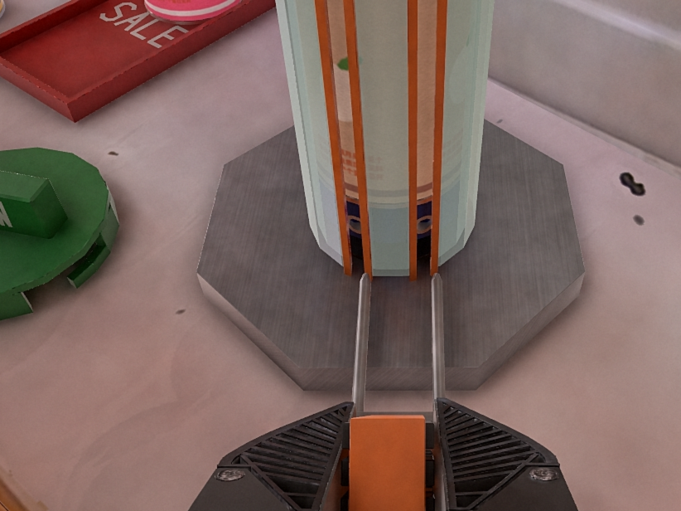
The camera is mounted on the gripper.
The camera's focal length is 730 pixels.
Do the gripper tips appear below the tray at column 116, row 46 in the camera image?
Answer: Yes.
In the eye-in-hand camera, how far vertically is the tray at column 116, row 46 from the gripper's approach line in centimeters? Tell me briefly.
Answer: Looks like 14.4cm up.
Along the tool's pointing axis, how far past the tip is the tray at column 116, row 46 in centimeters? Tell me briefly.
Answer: 24.5cm from the fingertips.
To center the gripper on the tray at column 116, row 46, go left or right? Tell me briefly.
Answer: Left for the tray at column 116, row 46.
